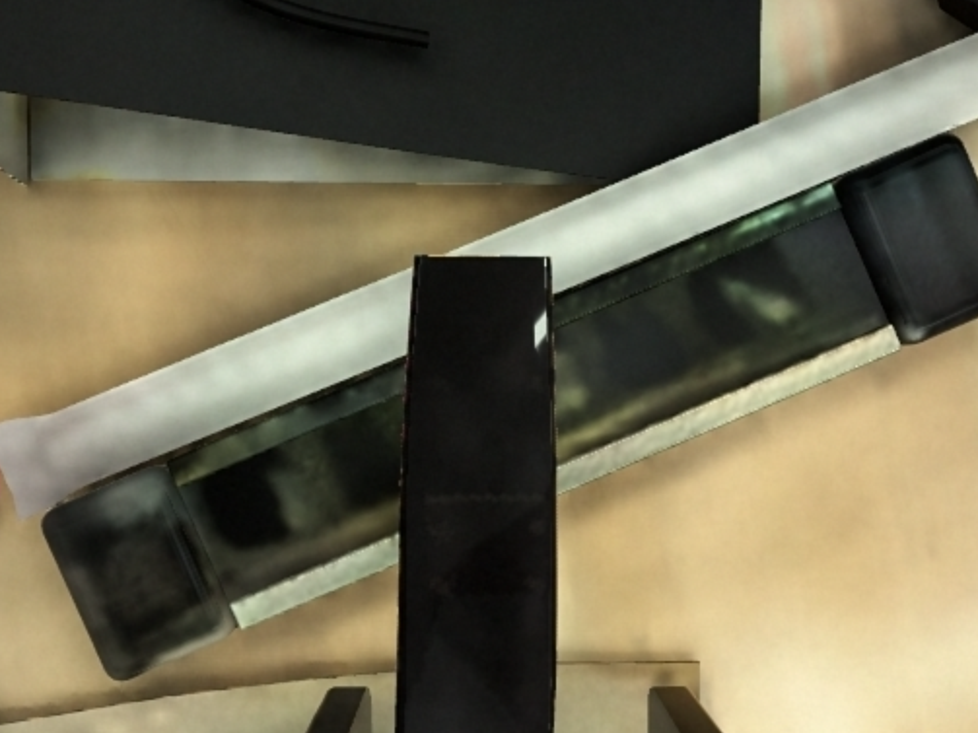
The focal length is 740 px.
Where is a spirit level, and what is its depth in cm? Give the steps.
Location: (862, 302)
Endpoints: (722, 227), (793, 394)
Size in pixels = √((793 − 722)² + (394 − 227)²) = 181 px
True size ≈ 3.9 cm
Distance = focal length × true size / size in pixels = 740 × 3.9 / 181 = 15.9 cm
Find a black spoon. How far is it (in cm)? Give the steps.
Location: (471, 541)
Endpoints: (398, 569), (557, 572)
Size in pixels = √((557 − 398)² + (572 − 569)²) = 159 px
True size ≈ 2.1 cm
Distance = focal length × true size / size in pixels = 740 × 2.1 / 159 = 9.8 cm
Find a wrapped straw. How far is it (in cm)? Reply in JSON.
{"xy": [961, 70], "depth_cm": 15.4}
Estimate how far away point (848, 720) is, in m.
0.176
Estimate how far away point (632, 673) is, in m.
0.171
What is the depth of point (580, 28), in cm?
15.8
